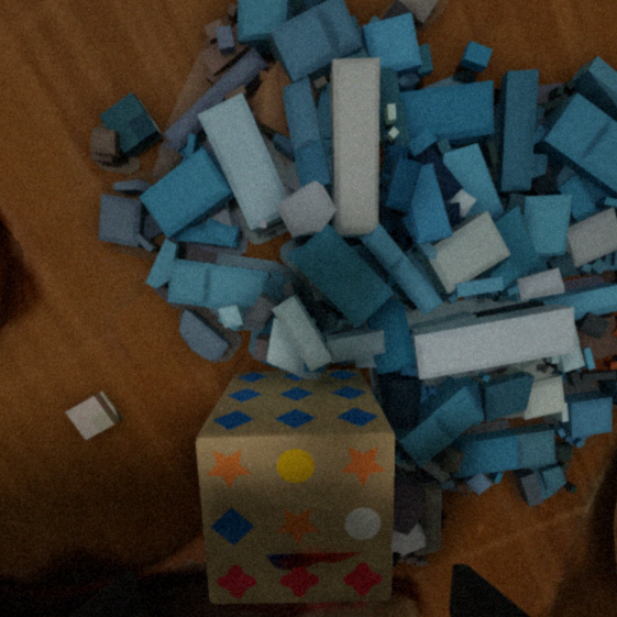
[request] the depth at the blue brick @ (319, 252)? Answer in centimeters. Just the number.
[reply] 10.7
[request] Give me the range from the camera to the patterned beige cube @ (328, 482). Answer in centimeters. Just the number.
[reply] 8.8
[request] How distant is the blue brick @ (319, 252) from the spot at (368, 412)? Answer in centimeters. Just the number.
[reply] 5.4
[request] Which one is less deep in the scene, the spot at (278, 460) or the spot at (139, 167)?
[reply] spot at (278, 460)
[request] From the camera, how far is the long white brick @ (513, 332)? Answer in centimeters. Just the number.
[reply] 11.9
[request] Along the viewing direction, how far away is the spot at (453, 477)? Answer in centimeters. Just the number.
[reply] 13.8
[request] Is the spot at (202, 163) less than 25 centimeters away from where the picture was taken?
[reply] Yes
